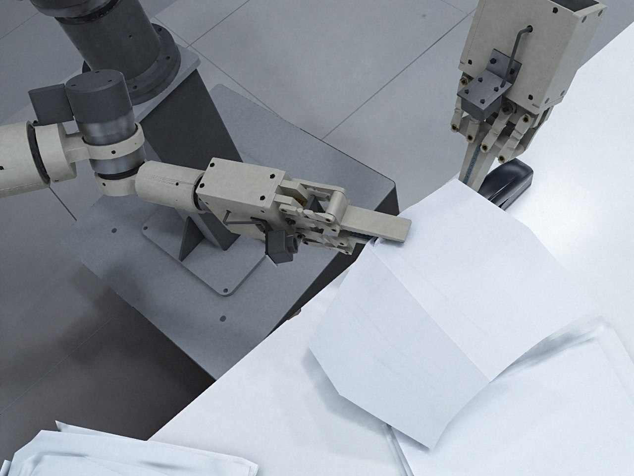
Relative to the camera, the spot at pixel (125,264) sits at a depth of 120 cm.
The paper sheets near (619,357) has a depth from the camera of 56 cm.
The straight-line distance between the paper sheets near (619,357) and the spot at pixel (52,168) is 57 cm.
